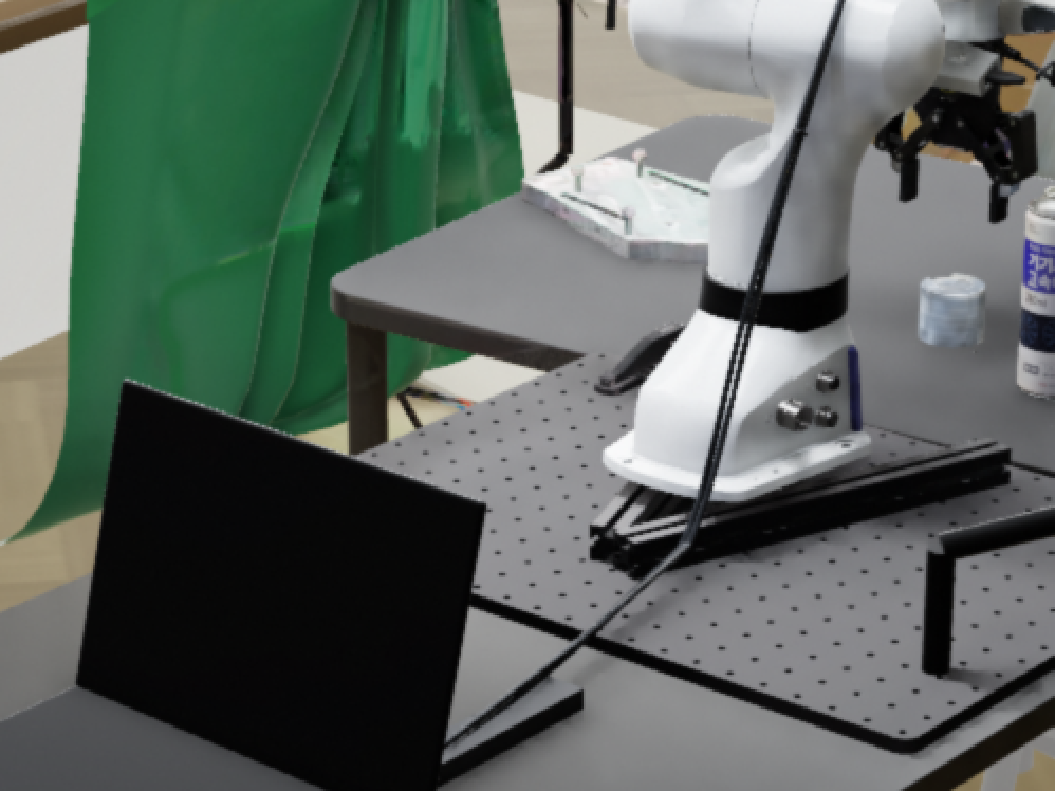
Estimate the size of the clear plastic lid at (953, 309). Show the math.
True size ≈ 5.8 cm
Edges: (919, 309), (985, 309)
Apparent size = 985 − 919 = 66 px
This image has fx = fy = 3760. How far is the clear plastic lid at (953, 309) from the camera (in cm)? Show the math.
Distance from the camera = focal length × true size / apparent size = 3760 × 5.8 / 66 = 330.4 cm
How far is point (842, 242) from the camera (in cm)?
292.3
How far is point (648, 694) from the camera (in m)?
2.712
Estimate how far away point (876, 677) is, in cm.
270.2
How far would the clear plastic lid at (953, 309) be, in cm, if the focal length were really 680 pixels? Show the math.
Distance from the camera = focal length × true size / apparent size = 680 × 5.8 / 66 = 59.8 cm
